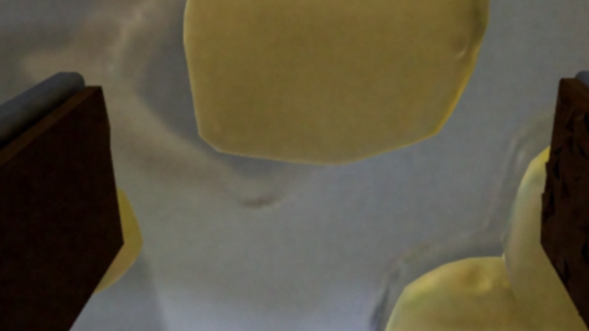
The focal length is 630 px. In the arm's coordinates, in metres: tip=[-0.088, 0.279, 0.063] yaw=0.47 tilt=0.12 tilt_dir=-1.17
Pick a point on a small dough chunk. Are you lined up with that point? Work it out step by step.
Small dough chunk: pixel (387, 61)
Going straight down, the gripper lands at: (331, 134)
Gap right in the picture ≈ 0.008 m
Gap up in the picture ≈ 0.012 m
Picture right, in the arm's axes = (cos(yaw), sin(yaw)) = (cos(0.47), sin(0.47)) = (0.892, 0.453)
Picture up, in the arm's axes = (-sin(yaw), cos(yaw)) = (-0.453, 0.892)
Move = gap right · picture right + gap up · picture up = 0.008 · (0.892, 0.453) + 0.012 · (-0.453, 0.892) = (0.002, 0.014) m
New position = tip + move = (-0.088, 0.279) + (0.002, 0.014) = (-0.086, 0.293) m
Length of the move = √(0.002² + 0.014²) = 0.014 m
Lined up (within 0.02 m)? 0.014 < 0.02, so yes
